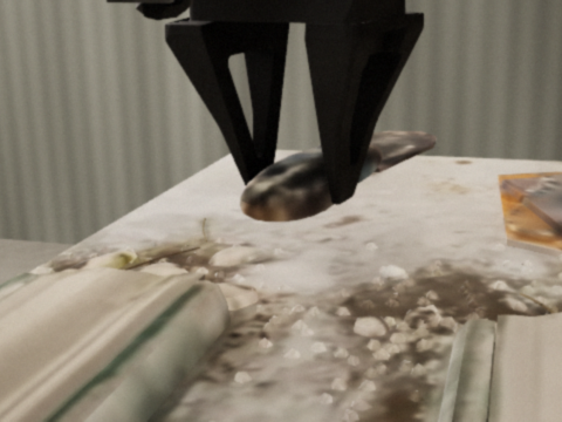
Question: Please report the distance between the lens and the orange sheet @ (519,218). (in millimetres)
Answer: Around 504 mm.

Question: Please report the distance between the lens and the long grey-green strip @ (139,366). (in millimetres)
Answer: Around 296 mm.

Question: Please report the distance between the lens and the surface at (552,388). (in millimetres)
Answer: Around 281 mm.

Question: Please report the distance between the lens and the surface at (0,386). (in millimetres)
Answer: Around 287 mm.

Question: Please report the distance between the lens and the surface at (212,22). (in millimetres)
Answer: Around 322 mm.

